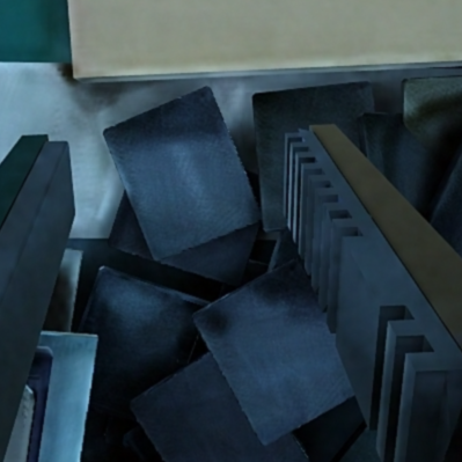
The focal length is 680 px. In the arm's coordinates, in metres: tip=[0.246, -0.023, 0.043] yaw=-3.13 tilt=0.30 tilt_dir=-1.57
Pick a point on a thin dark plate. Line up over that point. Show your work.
Thin dark plate: pixel (183, 177)
Going straight down, the gripper lands at: (176, 157)
Offset right in the picture ≈ 0.001 m
Offset up in the picture ≈ -0.004 m
Picture right, in the arm's axes = (cos(yaw), sin(yaw)) = (cos(-3.13), sin(-3.13)) = (-1.000, -0.012)
Picture up, in the arm's axes = (-sin(yaw), cos(yaw)) = (0.012, -1.000)
Move = offset right × picture right + offset up × picture up = 0.001 × (-1.000, -0.012) + (-0.004) × (0.012, -1.000) = (-0.001, 0.004) m
New position = tip + move = (0.246, -0.023) + (-0.001, 0.004) = (0.245, -0.019) m
Distance to move = √((-0.001)² + 0.004²) = 0.004 m
Lined up already (within 0.02 m)? 0.004 < 0.02, so yes
